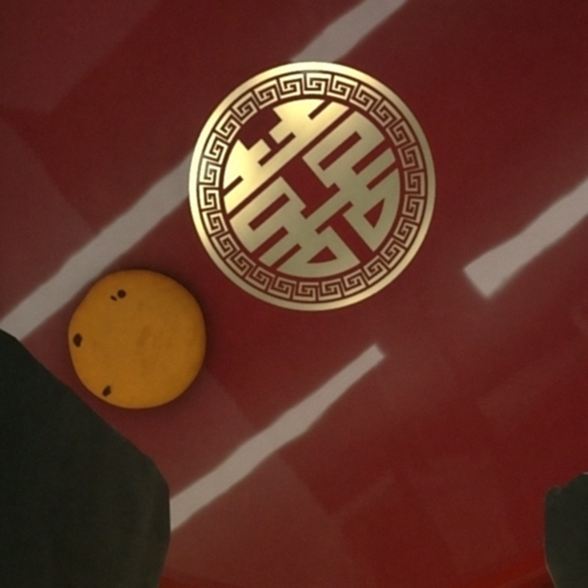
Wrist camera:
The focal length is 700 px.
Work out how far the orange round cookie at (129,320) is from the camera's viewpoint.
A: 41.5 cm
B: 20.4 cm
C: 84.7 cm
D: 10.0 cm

B

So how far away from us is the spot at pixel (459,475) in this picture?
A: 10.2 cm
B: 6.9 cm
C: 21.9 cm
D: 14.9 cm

C

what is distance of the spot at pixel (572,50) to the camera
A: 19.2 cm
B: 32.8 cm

A

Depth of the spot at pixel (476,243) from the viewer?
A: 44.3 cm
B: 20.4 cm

B

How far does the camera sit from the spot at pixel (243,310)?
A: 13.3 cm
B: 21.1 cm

B

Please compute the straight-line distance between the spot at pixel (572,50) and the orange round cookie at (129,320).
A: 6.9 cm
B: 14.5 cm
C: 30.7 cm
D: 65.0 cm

B

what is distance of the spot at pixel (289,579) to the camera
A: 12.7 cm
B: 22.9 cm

B

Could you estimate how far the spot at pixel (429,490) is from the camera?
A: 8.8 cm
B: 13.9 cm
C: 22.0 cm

C

